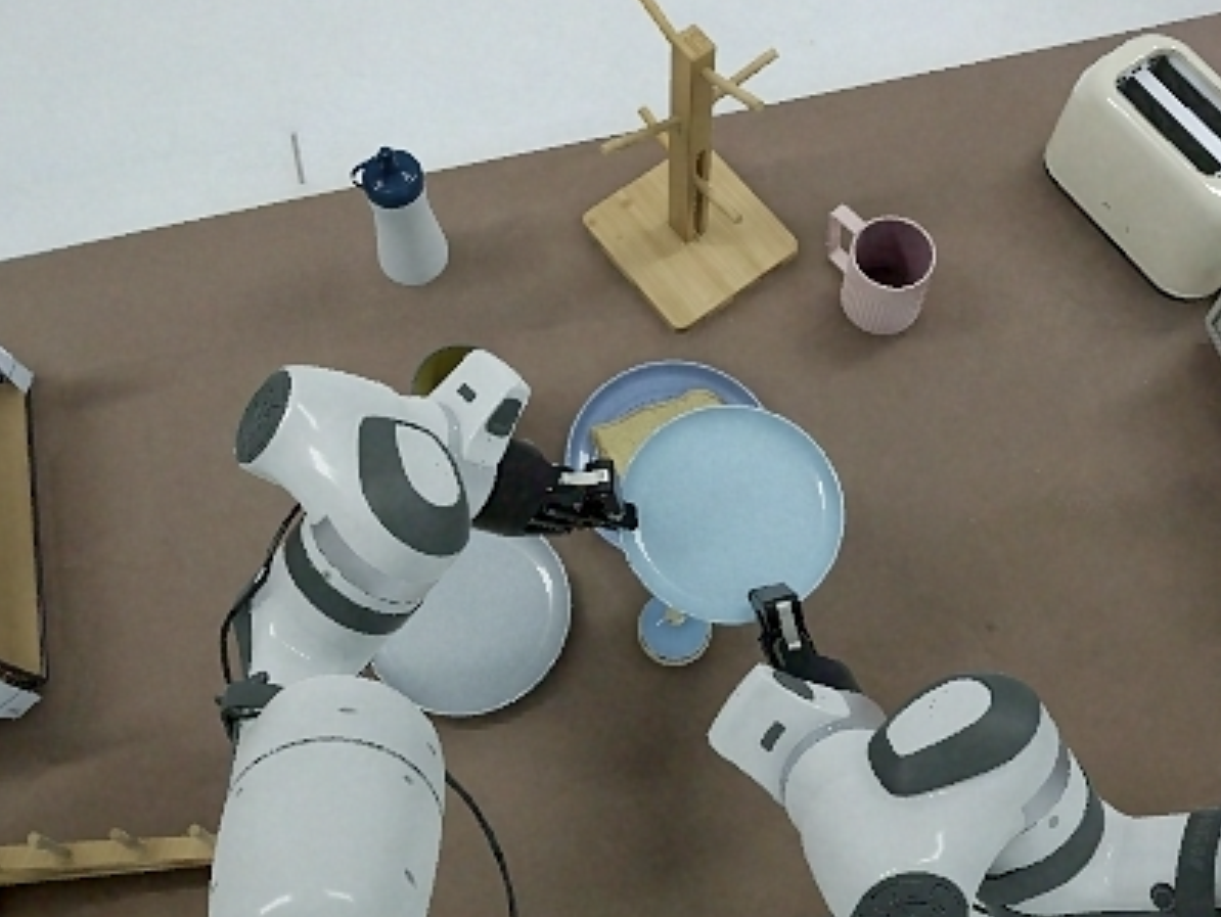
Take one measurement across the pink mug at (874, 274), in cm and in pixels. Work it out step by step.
True size ≈ 11.4 cm
Opposite edges: (863, 330), (886, 218)
Size in the image = sqrt((886 - 863)^2 + (330 - 218)^2) = 114 px
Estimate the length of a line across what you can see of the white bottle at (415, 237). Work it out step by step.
True size ≈ 6.2 cm
Opposite edges: (377, 246), (441, 232)
Size in the image = sqrt((441 - 377)^2 + (246 - 232)^2) = 66 px
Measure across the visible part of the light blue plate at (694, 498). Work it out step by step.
True size ≈ 18.5 cm
Opposite edges: (730, 404), (730, 624)
Size in the image = 624 - 404 = 220 px
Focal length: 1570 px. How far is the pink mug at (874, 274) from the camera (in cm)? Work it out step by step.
Depth = focal length * true size / size in the image = 1570 * 11.4 / 114 = 157.0 cm
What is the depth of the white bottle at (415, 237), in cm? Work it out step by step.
Depth = focal length * true size / size in the image = 1570 * 6.2 / 66 = 147.5 cm
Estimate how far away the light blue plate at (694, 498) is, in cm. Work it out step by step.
Depth = focal length * true size / size in the image = 1570 * 18.5 / 220 = 132.0 cm
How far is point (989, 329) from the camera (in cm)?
155.7
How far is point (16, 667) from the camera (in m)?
1.319
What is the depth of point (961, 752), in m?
0.948
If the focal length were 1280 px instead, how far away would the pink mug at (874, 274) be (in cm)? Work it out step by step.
Depth = focal length * true size / size in the image = 1280 * 11.4 / 114 = 128.0 cm
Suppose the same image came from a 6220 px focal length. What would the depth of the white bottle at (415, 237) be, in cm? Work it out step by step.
Depth = focal length * true size / size in the image = 6220 * 6.2 / 66 = 584.3 cm
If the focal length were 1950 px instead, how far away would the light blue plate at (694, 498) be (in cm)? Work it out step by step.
Depth = focal length * true size / size in the image = 1950 * 18.5 / 220 = 164.0 cm
